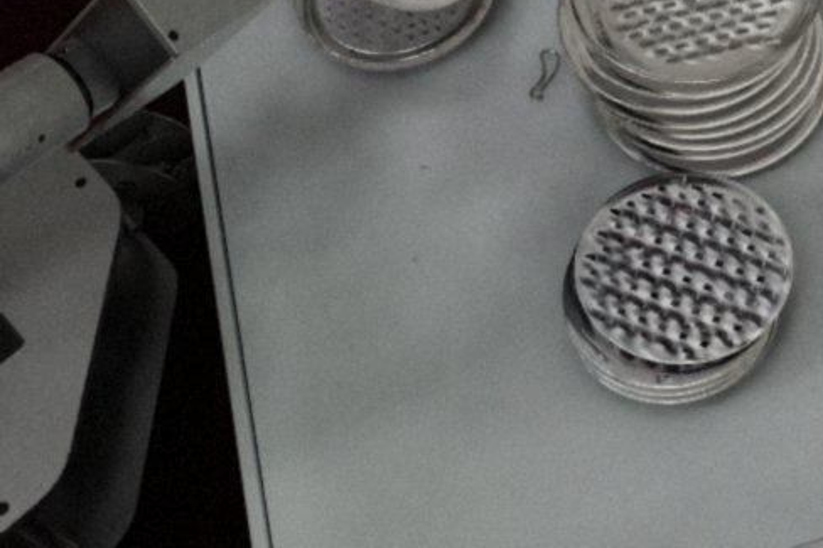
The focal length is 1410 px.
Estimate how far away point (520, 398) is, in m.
0.823
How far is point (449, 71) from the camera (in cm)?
95.0
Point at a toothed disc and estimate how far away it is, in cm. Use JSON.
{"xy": [729, 277], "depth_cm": 76.8}
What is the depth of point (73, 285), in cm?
138.2
